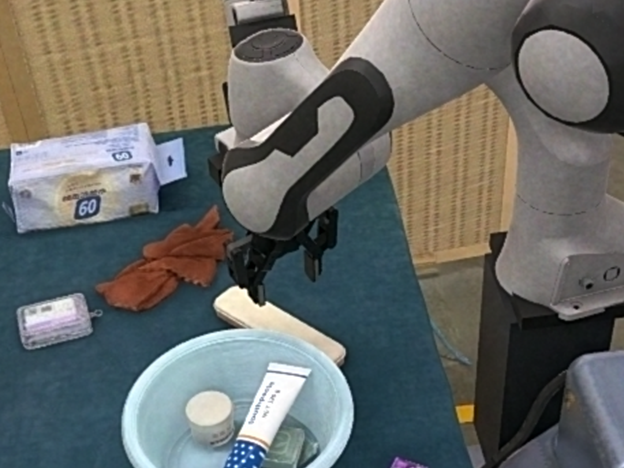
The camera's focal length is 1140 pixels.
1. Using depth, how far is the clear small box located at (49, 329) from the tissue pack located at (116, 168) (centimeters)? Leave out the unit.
27
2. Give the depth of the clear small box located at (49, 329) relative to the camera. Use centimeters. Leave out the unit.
147
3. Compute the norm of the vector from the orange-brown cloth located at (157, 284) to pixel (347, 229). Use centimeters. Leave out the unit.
28
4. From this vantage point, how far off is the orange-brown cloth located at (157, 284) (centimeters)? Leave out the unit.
153
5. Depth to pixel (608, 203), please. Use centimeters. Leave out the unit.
144
